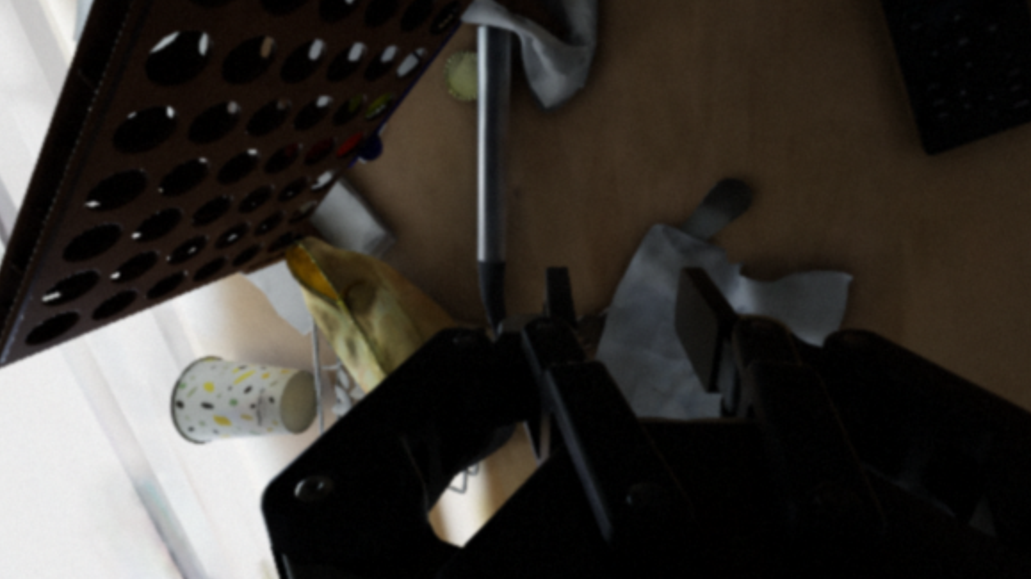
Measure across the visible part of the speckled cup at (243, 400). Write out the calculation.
Real size ≈ 7.0 cm
Edge pixels: (243, 363), (243, 437)
Size in pixels = 437 − 363 = 74 px
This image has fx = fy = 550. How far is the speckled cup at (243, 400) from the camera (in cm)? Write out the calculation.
Distance = focal length × real size ÷ size in pixels = 550 × 7.0 ÷ 74 = 52.0 cm
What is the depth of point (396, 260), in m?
0.469
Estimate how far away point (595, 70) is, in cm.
36.0
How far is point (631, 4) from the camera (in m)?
0.339
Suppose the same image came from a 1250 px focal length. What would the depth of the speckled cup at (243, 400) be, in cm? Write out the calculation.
Distance = focal length × real size ÷ size in pixels = 1250 × 7.0 ÷ 74 = 118.2 cm
